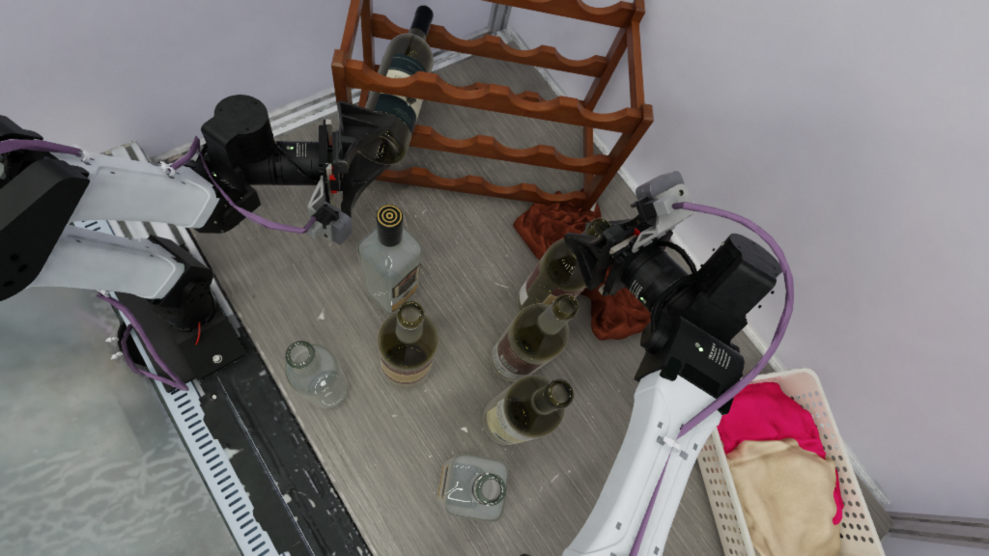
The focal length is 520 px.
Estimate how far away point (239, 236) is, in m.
0.826
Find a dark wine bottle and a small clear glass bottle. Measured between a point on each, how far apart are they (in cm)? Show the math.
Dark wine bottle: pixel (527, 411), depth ≈ 59.6 cm
Small clear glass bottle: pixel (321, 375), depth ≈ 58.0 cm
Offset in the image plane ≈ 23.7 cm
Depth offset = 59.6 − 58.0 = 1.6 cm
Total distance = √(offset in the image plane² + depth offset²) = √(23.7² + 1.6²) = 23.8 cm
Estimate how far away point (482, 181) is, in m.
0.894
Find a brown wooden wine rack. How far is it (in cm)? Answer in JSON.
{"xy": [584, 114], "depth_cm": 72.0}
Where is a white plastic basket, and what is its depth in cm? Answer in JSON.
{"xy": [801, 386], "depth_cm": 85.0}
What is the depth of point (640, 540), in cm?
37.4
